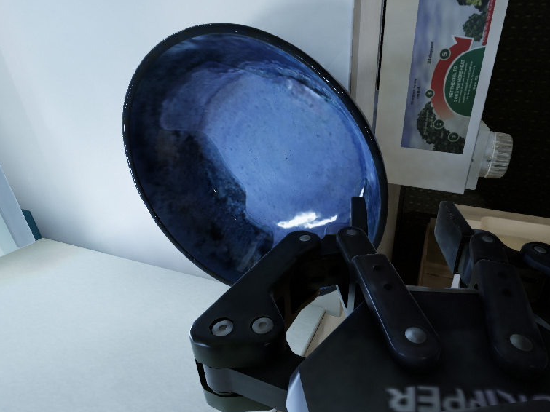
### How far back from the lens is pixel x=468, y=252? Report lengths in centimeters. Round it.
The depth is 11 centimeters.

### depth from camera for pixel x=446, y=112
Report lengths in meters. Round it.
Approximately 0.32 meters.

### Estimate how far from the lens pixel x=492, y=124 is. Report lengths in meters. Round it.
About 0.77 meters from the camera.

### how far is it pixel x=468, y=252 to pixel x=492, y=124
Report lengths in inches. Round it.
35 inches or so.

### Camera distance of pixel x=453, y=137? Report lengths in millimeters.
Estimated at 329 millimeters.

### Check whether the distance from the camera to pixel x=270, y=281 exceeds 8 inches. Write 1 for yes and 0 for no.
0

